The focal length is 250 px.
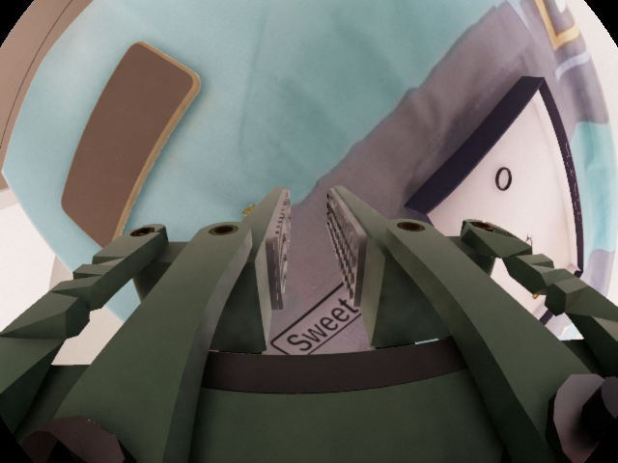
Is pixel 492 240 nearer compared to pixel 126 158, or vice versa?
pixel 492 240

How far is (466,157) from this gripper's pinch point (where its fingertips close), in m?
0.128

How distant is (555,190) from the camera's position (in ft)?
0.614

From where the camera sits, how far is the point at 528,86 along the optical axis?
0.131 meters

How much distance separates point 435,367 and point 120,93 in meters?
0.213

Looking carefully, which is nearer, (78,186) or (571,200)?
(78,186)

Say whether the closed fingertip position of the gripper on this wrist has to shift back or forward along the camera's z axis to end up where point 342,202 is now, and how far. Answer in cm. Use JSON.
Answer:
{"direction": "back", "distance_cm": 3.0}

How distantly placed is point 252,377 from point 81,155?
0.220 m

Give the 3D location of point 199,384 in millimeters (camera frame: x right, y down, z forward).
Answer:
(-10, 14, 18)

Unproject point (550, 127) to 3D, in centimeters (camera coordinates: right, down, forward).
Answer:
(25.0, -10.7, 15.2)

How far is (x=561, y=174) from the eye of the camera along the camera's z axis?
174 mm

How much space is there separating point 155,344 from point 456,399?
2.8 centimetres

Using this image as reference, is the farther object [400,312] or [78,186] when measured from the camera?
[78,186]

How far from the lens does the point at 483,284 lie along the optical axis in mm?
26

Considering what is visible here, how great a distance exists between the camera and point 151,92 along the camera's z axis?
0.126 meters

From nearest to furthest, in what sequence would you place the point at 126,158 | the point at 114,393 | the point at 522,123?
the point at 114,393 < the point at 126,158 < the point at 522,123

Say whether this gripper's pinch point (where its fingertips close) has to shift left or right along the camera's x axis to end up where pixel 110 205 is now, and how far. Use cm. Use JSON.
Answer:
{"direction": "left", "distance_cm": 15.3}

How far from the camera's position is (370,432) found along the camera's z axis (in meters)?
0.015

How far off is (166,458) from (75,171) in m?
0.230

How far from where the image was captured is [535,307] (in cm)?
24.7

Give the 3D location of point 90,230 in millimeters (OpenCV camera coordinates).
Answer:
(-184, -1, 152)

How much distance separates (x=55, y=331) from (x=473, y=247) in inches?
2.89

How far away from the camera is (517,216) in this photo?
0.192 m

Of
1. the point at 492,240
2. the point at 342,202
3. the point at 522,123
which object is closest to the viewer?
the point at 492,240

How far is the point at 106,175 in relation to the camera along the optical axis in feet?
0.460

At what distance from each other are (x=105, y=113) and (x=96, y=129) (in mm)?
15

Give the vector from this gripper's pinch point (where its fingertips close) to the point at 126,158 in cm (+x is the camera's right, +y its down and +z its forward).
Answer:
(-13.1, -4.2, 1.6)
